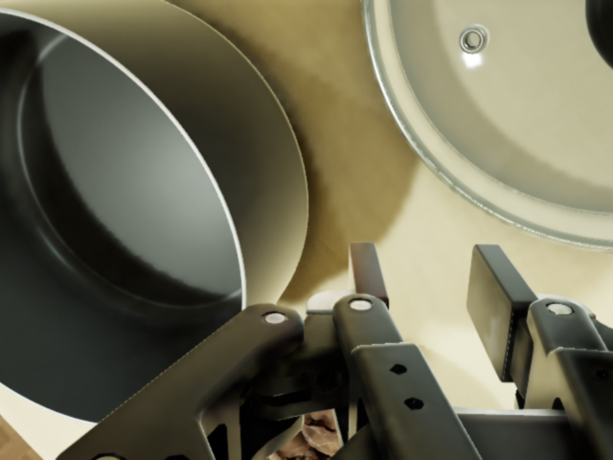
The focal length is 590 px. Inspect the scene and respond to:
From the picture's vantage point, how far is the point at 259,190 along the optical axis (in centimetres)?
24.1

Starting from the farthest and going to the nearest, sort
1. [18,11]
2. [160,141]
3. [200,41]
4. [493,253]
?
1. [160,141]
2. [200,41]
3. [18,11]
4. [493,253]

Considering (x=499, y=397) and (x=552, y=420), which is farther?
(x=499, y=397)

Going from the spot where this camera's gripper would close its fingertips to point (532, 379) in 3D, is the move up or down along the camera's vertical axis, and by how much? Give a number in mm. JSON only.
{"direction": "down", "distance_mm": 18}

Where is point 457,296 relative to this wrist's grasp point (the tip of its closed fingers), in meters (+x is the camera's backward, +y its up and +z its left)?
(-0.134, -0.022, -0.045)

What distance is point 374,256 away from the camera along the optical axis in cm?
15.6

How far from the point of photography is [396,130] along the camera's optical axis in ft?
0.913

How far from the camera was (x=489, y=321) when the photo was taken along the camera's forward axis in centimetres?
14.9

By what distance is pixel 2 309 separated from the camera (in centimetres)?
34.0

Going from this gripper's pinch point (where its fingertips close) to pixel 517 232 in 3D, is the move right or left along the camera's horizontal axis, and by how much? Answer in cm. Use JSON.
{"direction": "right", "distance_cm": 6.7}

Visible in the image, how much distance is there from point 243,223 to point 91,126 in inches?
6.05

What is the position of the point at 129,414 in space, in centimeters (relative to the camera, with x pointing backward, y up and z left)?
(-9.1, -2.9, 2.8)

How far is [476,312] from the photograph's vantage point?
0.532 ft

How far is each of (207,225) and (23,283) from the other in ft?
0.408

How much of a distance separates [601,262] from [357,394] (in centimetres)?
21.5

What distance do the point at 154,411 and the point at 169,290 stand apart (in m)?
0.280

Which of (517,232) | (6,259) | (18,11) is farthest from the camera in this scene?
(6,259)

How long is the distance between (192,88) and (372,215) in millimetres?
118

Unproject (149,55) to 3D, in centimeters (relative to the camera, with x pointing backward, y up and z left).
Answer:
(-22.1, 6.6, 5.9)

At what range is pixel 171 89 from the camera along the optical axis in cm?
21.5

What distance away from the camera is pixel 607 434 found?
3.21 inches

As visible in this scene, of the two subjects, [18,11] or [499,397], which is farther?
[499,397]

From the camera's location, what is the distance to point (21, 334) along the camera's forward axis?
33.7 centimetres

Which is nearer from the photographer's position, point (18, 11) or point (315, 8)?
point (18, 11)

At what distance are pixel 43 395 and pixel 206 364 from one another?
253 mm

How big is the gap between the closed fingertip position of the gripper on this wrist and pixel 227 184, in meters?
0.085

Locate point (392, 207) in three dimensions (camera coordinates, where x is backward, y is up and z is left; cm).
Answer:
(-29.6, 1.1, -4.3)
